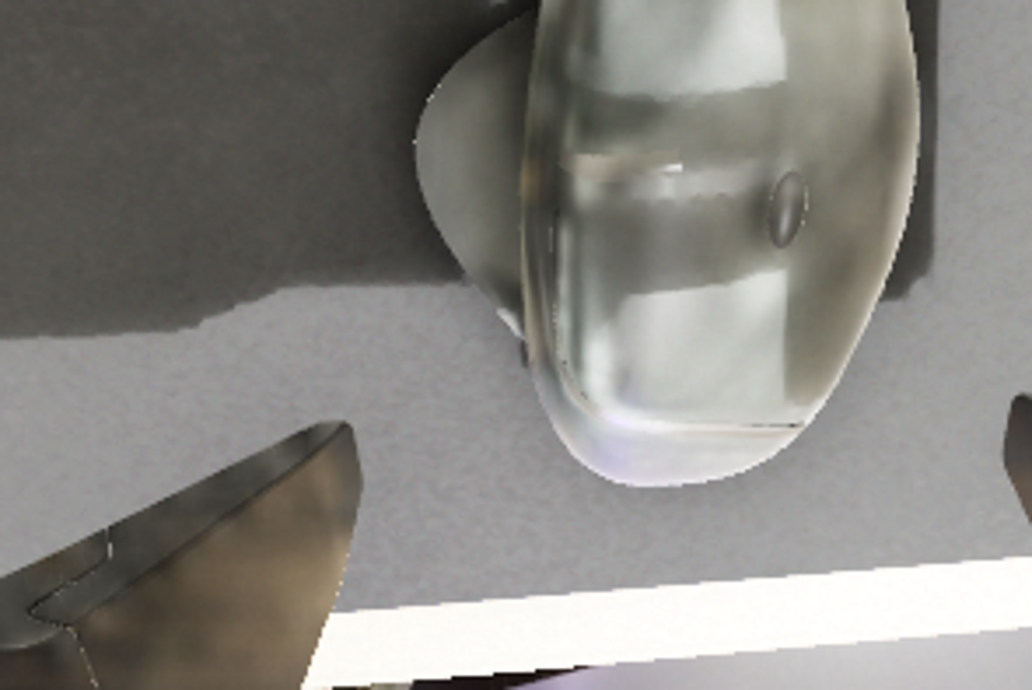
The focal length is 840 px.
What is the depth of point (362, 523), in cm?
18.2
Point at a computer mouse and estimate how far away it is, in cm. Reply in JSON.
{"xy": [645, 218], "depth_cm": 11.4}
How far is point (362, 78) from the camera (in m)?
0.155
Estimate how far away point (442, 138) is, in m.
0.144
